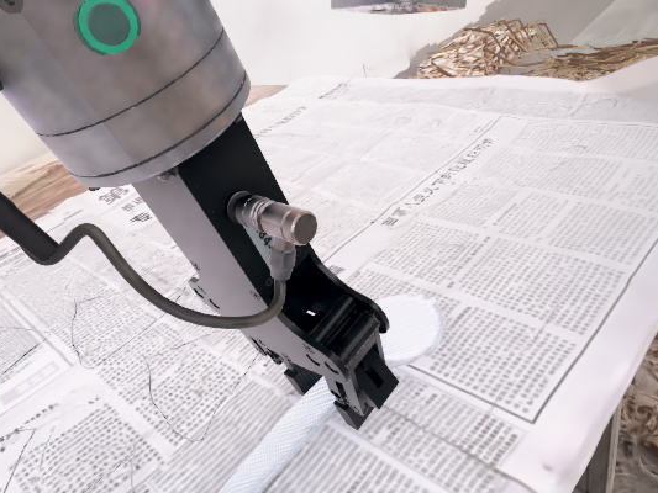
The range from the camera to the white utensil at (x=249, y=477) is 21.0 centimeters.
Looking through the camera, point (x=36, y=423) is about 29.4 centimeters away.
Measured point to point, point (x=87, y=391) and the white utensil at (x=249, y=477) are 14.8 centimeters apart.
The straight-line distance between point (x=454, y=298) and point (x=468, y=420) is 8.3 centimeters.
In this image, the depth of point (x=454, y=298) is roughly 29.8 centimeters.
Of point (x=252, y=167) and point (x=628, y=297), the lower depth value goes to point (x=252, y=167).
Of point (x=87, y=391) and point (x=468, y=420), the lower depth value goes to point (x=468, y=420).
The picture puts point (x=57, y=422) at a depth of 29.2 centimeters.
